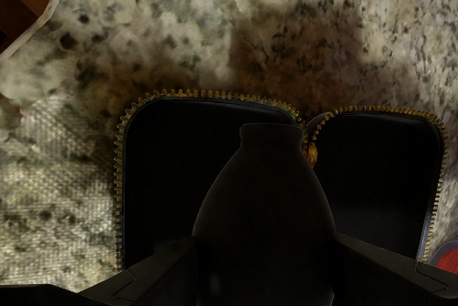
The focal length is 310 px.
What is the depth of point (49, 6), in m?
0.139
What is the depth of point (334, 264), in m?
0.095
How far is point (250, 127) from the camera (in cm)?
10.4
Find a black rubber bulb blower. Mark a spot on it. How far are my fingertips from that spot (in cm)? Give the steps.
Where the fingertips would meet: pixel (259, 249), depth ≈ 10.8 cm
Black rubber bulb blower: pixel (285, 222), depth ≈ 9.1 cm
Ahead = object depth - fingertip depth = 9.1 - 10.8 = -1.7 cm
Right of the fingertips ≈ 0.7 cm
Down from the fingertips ≈ -1.1 cm
Distance = √(ahead² + right² + down²) = √((-1.7)² + 0.7² + (-1.1)²) = 2.1 cm
